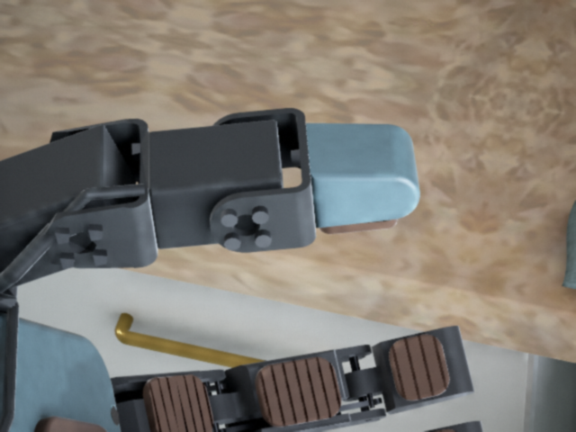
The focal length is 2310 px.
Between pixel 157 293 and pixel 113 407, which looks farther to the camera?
pixel 157 293

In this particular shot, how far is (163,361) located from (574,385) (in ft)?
1.062

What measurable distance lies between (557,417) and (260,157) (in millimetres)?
914

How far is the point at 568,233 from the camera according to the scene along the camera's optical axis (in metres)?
1.152

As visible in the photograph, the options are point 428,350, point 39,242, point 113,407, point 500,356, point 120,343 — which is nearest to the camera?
point 39,242

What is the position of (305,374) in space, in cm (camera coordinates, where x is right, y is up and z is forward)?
(0.5, -4.5, 64.9)

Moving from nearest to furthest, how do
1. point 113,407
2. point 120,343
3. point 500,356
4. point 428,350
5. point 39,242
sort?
point 39,242
point 113,407
point 428,350
point 500,356
point 120,343

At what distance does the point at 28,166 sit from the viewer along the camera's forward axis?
1.761ft

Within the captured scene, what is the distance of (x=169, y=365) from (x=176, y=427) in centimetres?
68.1

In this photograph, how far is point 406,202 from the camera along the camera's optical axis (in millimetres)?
528

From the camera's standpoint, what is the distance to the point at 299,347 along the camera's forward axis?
4.095 ft

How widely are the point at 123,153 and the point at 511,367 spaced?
683 millimetres

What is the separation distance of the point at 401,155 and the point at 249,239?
0.132ft

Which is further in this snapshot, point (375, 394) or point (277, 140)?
point (375, 394)

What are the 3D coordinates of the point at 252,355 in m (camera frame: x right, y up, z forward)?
(-0.019, -0.077, 1.267)

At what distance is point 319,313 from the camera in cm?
121.8

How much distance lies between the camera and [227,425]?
2.149 ft

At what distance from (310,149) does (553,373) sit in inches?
32.15

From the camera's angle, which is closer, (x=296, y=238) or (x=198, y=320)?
(x=296, y=238)

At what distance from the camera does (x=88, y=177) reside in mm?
524

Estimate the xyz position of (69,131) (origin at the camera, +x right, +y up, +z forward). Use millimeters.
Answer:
(-51, 20, 542)

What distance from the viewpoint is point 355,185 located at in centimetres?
52.5

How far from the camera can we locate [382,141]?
1.750ft
